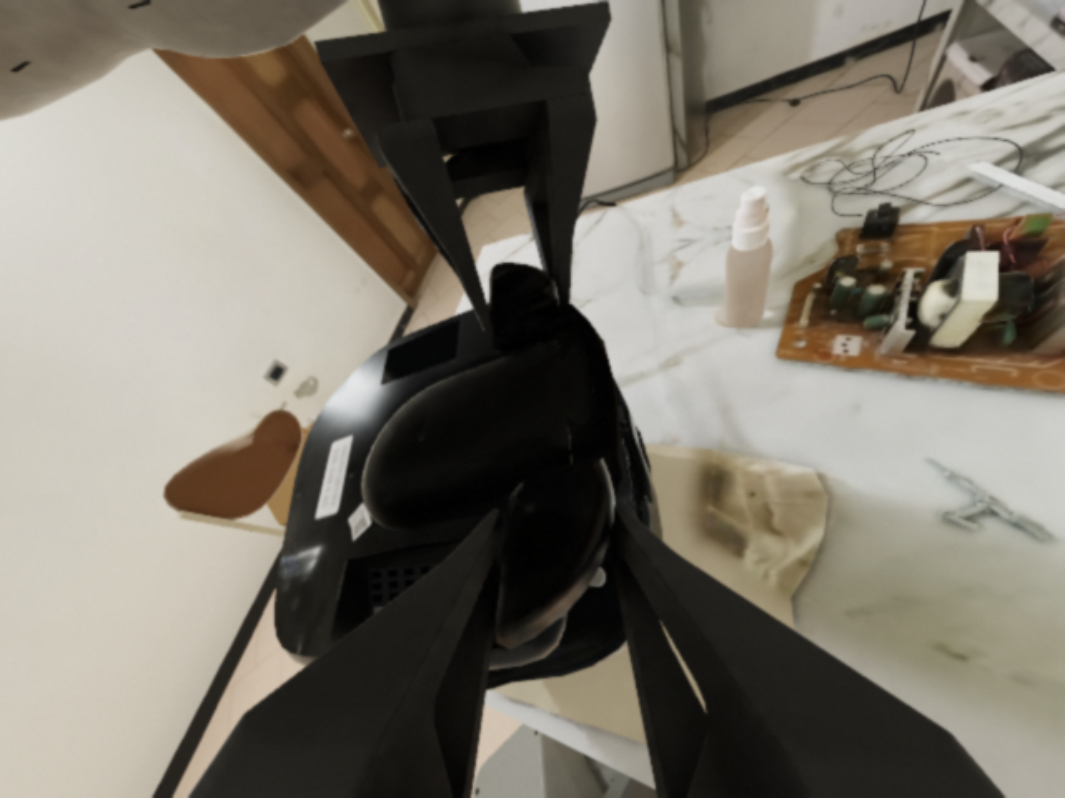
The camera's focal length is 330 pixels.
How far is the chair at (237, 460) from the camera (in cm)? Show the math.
Actual size: about 40.7 cm
Endpoints: (220, 524), (252, 409)
Size in pixels = sqrt((252 - 220)^2 + (524 - 409)^2) = 119 px
Distance = focal length * actual size / size in pixels = 330 * 40.7 / 119 = 112.9 cm
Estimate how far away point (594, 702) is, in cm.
22.3
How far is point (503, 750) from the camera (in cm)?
75.3
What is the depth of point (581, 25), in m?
0.12
